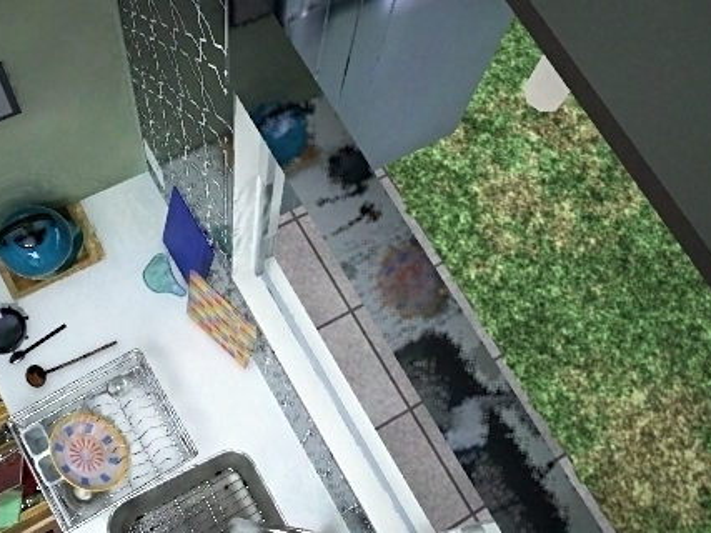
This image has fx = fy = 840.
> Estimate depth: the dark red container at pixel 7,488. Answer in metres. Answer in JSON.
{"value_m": 2.28}
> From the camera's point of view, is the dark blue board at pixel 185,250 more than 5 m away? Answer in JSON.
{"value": false}
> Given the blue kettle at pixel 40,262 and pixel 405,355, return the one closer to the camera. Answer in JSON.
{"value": "pixel 405,355"}
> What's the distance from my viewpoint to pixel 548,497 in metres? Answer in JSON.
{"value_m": 0.95}
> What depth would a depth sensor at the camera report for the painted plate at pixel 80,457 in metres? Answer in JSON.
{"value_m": 2.18}
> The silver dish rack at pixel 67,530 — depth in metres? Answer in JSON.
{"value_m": 2.09}
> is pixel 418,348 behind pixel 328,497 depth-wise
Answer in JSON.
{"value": false}
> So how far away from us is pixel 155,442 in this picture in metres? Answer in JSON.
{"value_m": 2.31}
